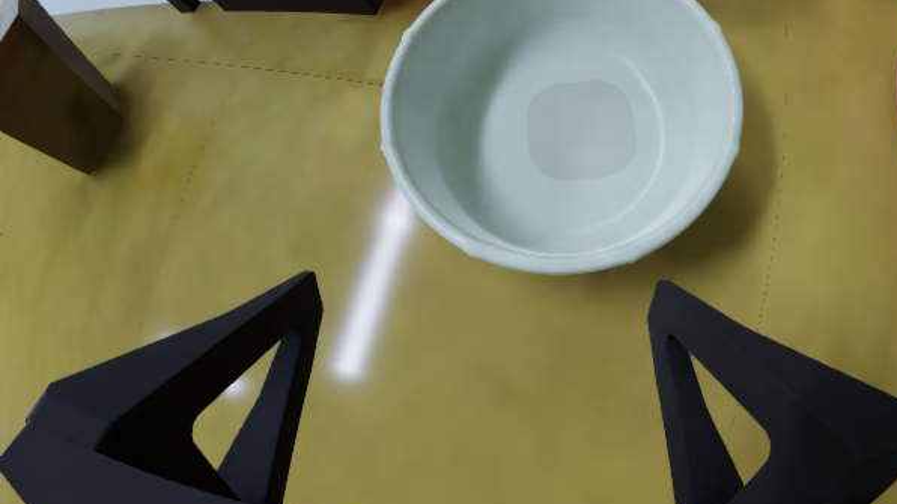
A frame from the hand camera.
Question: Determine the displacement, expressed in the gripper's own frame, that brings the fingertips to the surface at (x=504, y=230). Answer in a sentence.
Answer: It's 0.015 metres right, 0.196 metres down and 0.325 metres forward in the gripper's frame.

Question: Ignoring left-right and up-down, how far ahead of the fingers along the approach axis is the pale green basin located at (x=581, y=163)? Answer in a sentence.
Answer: It's 0.378 metres.

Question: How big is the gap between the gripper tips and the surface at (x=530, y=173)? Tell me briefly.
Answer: roughly 0.413 metres

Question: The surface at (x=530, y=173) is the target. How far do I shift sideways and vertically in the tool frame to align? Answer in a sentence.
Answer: Shift 0.044 metres right and 0.156 metres down.

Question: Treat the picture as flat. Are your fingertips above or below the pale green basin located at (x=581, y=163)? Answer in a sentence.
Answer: In the picture, the fingertips are below the pale green basin located at (x=581, y=163).

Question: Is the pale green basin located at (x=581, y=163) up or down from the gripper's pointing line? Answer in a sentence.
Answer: Move down.

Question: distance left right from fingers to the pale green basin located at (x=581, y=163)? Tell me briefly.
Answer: 0.101 metres right, more or less.

